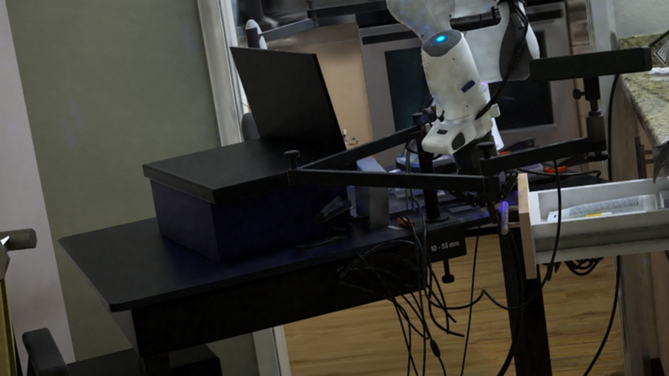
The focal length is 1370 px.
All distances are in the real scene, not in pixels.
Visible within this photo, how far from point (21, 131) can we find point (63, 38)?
260 millimetres

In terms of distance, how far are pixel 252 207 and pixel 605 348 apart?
167.2 centimetres

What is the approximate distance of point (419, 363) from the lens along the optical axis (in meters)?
3.96

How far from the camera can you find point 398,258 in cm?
259.4

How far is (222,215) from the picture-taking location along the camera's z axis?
8.201 ft

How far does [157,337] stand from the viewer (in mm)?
2459

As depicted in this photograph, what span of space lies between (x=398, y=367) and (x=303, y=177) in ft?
6.03

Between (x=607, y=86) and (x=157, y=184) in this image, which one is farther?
(x=607, y=86)

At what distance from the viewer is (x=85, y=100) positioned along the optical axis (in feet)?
11.52

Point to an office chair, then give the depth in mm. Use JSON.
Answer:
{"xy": [42, 354], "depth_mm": 2325}

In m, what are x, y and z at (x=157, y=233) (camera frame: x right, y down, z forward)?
(-0.366, 0.094, 2.837)

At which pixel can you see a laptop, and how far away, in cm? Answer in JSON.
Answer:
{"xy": [268, 81], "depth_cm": 272.7}

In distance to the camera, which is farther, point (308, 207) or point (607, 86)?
point (607, 86)

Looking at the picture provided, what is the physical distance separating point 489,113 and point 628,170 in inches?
44.68

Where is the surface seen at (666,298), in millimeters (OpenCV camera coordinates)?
(734, 245, 3029)

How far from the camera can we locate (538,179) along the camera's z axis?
2.75 m

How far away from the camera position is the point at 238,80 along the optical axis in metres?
3.51

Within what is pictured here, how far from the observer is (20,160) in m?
3.46
